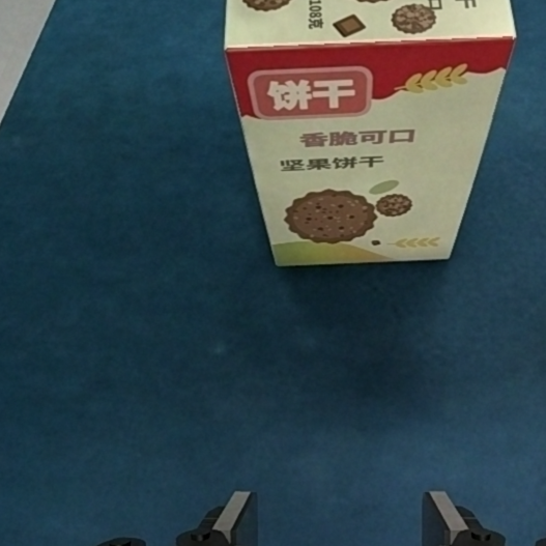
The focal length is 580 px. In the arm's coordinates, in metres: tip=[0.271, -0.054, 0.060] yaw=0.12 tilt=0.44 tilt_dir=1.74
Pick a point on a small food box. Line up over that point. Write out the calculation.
Small food box: pixel (388, 116)
Where the gripper would land: (343, 542)
Error right in the picture ≈ 0.018 m
Error up in the picture ≈ 0.151 m
Picture right, in the arm's axes = (cos(yaw), sin(yaw)) = (cos(0.12), sin(0.12)) = (0.993, 0.120)
Picture up, in the arm's axes = (-sin(yaw), cos(yaw)) = (-0.120, 0.993)
Move = error right × picture right + error up × picture up = 0.018 × (0.993, 0.120) + 0.151 × (-0.120, 0.993) = (0.000, 0.152) m
New position = tip + move = (0.271, -0.054) + (0.000, 0.152) = (0.271, 0.098) m
Distance to move = √(0.000² + 0.152²) = 0.152 m
Lined up before the move (within 0.02 m)? 0.152 ≥ 0.02, so no
